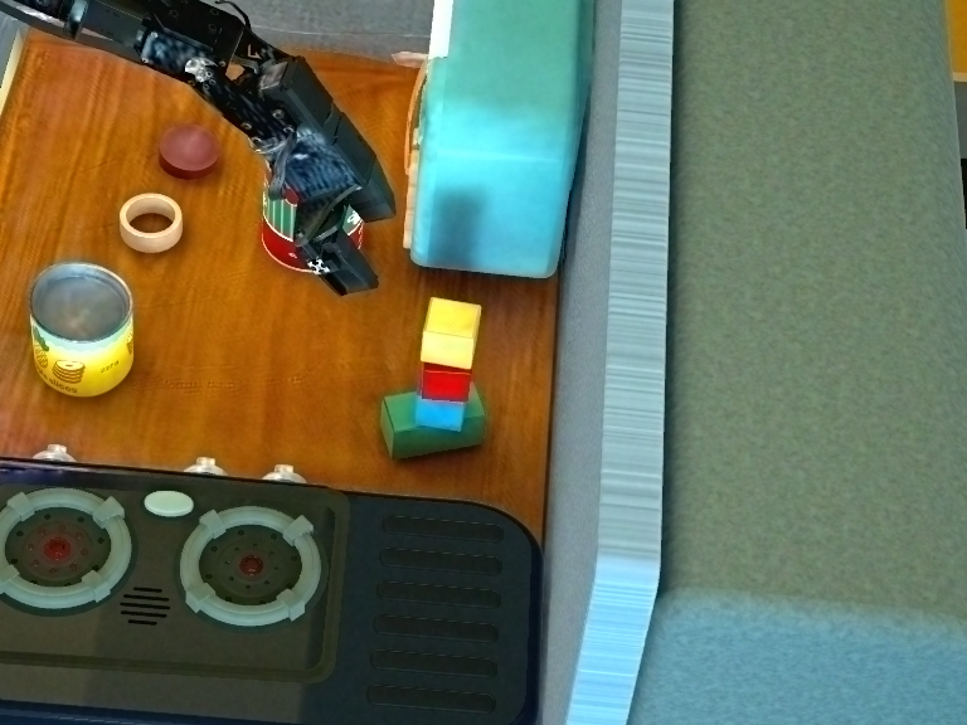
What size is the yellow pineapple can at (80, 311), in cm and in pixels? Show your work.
Real span ≈ 8.6 cm
Edges: (80, 261), (80, 397)
Span in the image = 397 - 261 = 136 px
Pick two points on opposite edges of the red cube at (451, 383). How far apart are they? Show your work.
Real span ≈ 2.9 cm
Edges: (422, 380), (469, 385)
Span in the image = √((469 - 422)² + (385 - 380)²) = 47 px
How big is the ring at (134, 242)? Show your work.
Real span ≈ 4.2 cm
Edges: (119, 223), (182, 223)
Span in the image = 182 - 119 = 63 px
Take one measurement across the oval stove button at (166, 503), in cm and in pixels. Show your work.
Real span ≈ 2.9 cm
Edges: (145, 503), (193, 503)
Span in the image = 193 - 145 = 48 px
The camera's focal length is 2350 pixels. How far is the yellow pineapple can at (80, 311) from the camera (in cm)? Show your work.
Depth = focal length · real span / span in the image = 2350 · 8.6 / 136 = 148.6 cm
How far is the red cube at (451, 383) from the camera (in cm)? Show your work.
Depth = focal length · real span / span in the image = 2350 · 2.9 / 47 = 145.0 cm
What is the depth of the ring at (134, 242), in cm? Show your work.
Depth = focal length · real span / span in the image = 2350 · 4.2 / 63 = 156.7 cm
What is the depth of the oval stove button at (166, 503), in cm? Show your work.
Depth = focal length · real span / span in the image = 2350 · 2.9 / 48 = 142.0 cm
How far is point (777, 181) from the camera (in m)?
1.247
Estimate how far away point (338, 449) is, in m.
1.486
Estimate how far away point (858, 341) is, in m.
1.180
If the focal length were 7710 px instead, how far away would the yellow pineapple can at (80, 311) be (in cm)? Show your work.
Depth = focal length · real span / span in the image = 7710 · 8.6 / 136 = 487.5 cm
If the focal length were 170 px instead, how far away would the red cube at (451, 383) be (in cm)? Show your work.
Depth = focal length · real span / span in the image = 170 · 2.9 / 47 = 10.5 cm
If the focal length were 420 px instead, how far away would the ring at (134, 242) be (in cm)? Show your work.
Depth = focal length · real span / span in the image = 420 · 4.2 / 63 = 28.0 cm
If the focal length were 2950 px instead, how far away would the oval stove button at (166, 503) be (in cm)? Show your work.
Depth = focal length · real span / span in the image = 2950 · 2.9 / 48 = 178.2 cm
